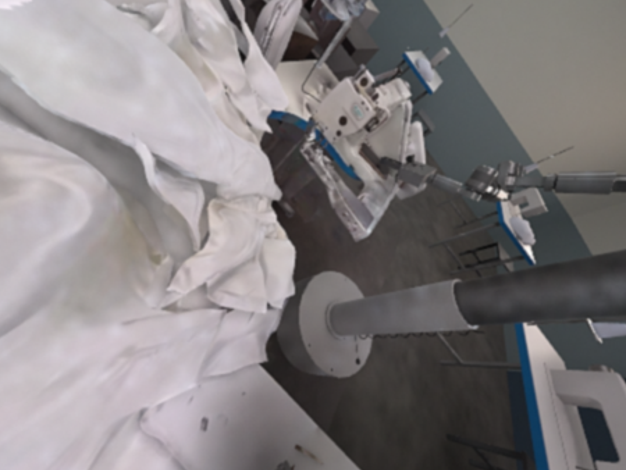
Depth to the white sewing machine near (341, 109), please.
Estimated at 22.8 inches.
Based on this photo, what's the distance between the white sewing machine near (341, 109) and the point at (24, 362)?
That's roughly 26.0 inches.
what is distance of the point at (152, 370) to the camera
That's 11.1 inches.
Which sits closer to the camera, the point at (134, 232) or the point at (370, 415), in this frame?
The point at (134, 232) sits closer.
